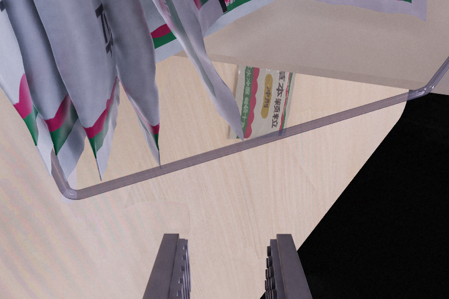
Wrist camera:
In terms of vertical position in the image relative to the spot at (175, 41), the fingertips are further down.
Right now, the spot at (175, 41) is 7.7 cm from the gripper tips.
